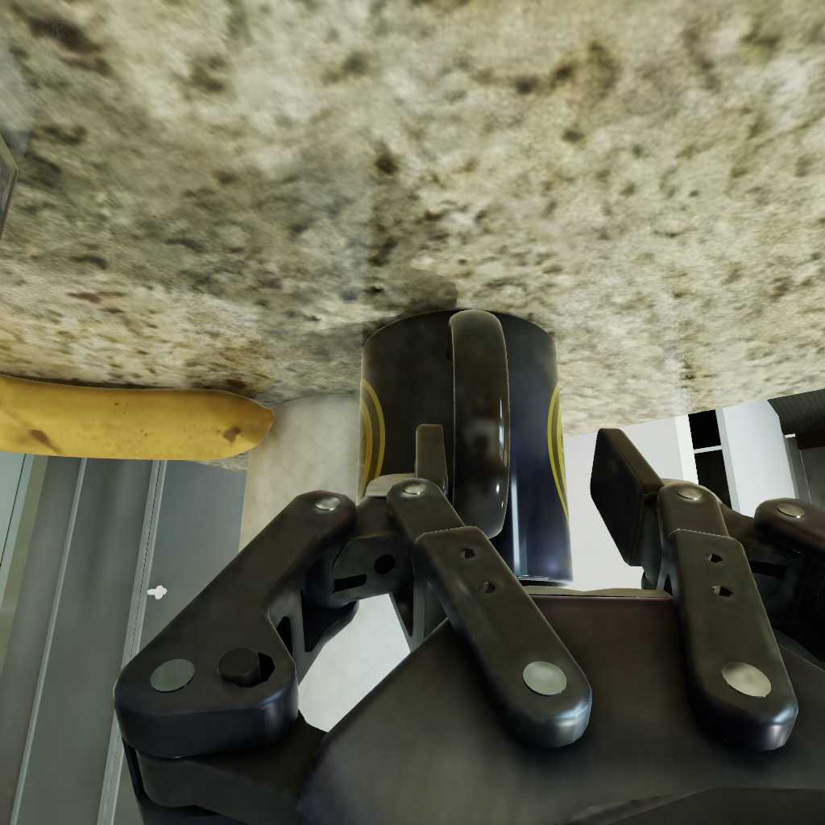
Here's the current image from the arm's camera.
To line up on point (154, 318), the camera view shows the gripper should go up.
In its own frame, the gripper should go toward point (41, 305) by seventeen centimetres left and three centimetres up.
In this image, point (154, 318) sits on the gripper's left.
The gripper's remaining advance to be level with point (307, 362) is ten centimetres.
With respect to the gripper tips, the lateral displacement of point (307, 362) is eight centimetres left.
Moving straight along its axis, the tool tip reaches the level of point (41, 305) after six centimetres.
